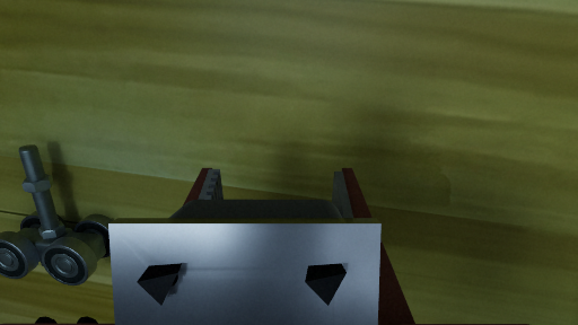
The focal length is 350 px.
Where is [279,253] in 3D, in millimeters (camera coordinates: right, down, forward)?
(-1, 9, 35)

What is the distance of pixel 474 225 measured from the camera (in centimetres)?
23.2

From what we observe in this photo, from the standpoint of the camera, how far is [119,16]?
0.21 meters

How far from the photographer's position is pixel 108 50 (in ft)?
0.73

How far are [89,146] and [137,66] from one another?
73 millimetres

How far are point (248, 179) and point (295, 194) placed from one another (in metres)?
0.03

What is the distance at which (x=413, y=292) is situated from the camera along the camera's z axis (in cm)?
25.9

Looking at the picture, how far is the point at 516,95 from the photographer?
198mm

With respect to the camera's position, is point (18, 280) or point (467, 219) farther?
point (18, 280)

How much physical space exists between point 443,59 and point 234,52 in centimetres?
12.0

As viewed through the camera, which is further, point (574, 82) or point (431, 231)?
point (431, 231)

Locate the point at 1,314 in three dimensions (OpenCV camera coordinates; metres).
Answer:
(-0.275, 0.145, 0.338)

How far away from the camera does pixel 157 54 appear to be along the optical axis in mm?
220

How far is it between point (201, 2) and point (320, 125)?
0.329ft

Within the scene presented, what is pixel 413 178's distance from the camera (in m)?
0.23

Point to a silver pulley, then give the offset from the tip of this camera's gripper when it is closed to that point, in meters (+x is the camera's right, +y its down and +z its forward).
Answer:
[89, 240], offset (-0.140, 0.046, 0.121)

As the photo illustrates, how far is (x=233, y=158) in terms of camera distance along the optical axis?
0.24 meters

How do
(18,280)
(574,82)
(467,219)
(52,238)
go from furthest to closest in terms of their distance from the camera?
(18,280)
(52,238)
(467,219)
(574,82)
